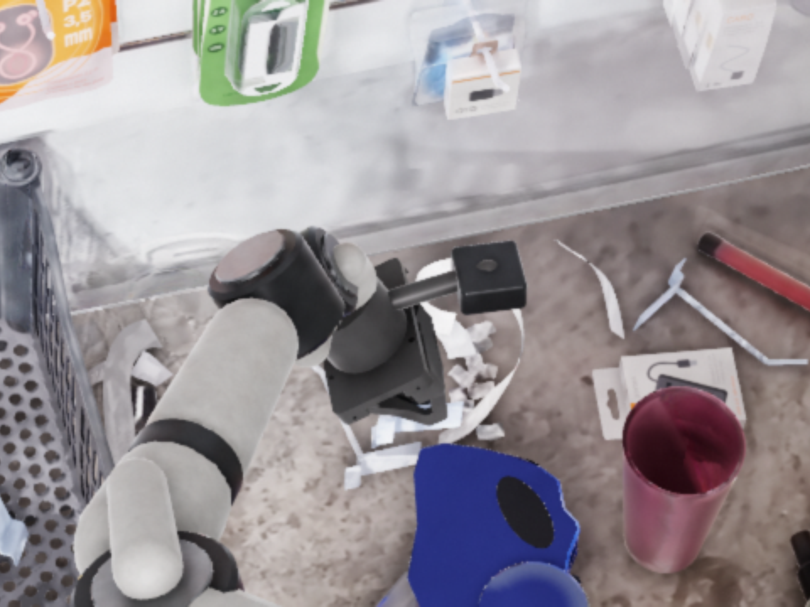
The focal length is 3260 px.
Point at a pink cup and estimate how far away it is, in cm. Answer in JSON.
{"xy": [685, 451], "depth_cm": 219.9}
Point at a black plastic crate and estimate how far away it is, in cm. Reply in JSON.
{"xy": [31, 241], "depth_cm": 217.2}
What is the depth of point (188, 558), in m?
1.670
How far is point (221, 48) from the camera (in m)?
2.037
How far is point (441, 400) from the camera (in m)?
2.102
